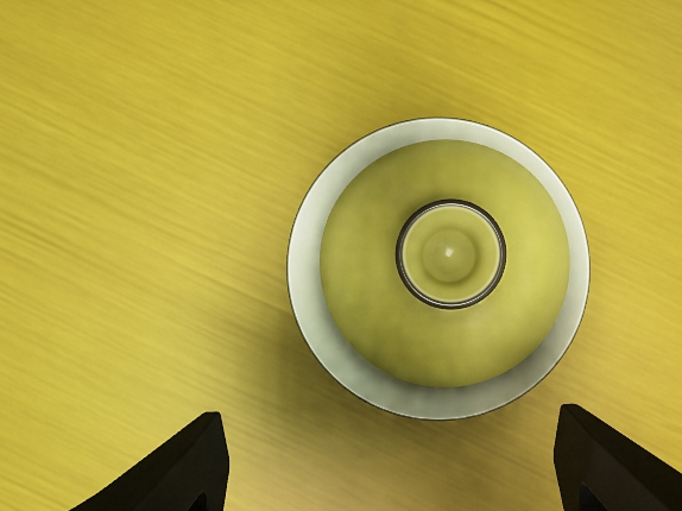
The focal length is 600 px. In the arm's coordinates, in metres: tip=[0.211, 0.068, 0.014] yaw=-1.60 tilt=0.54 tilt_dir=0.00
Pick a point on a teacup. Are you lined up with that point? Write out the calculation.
Teacup: at (447, 403)
Going straight down, the gripper lands at: (391, 386)
Error right in the image ≈ 0.016 m
Error up in the image ≈ -0.006 m
Image right, in the arm's axes = (cos(yaw), sin(yaw)) = (cos(-1.60), sin(-1.60)) = (-0.029, -1.000)
Image up, in the arm's axes = (-sin(yaw), cos(yaw)) = (1.000, -0.029)
Move = error right × image right + error up × image up = 0.016 × (-0.029, -1.000) + (-0.006) × (1.000, -0.029) = (-0.006, -0.016) m
Target = tip + move = (0.211, 0.068) + (-0.006, -0.016) = (0.205, 0.052) m
Distance to move = √((-0.006)² + (-0.016)²) = 0.017 m
Lined up (within 0.02 m)? 0.017 < 0.02, so yes
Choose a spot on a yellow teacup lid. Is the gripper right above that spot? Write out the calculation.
Yellow teacup lid: at (488, 273)
Going straight down, the gripper lands at: (391, 386)
Error right in the image ≈ 0.025 m
Error up in the image ≈ 0.032 m
Image right, in the arm's axes = (cos(yaw), sin(yaw)) = (cos(-1.60), sin(-1.60)) = (-0.029, -1.000)
Image up, in the arm's axes = (-sin(yaw), cos(yaw)) = (1.000, -0.029)
Move = error right × image right + error up × image up = 0.025 × (-0.029, -1.000) + 0.032 × (1.000, -0.029) = (0.031, -0.026) m
Target = tip + move = (0.211, 0.068) + (0.031, -0.026) = (0.242, 0.042) m
Distance to move = √(0.031² + (-0.026)²) = 0.040 m
Lined up (within 0.02 m)? 0.040 ≥ 0.02, so no
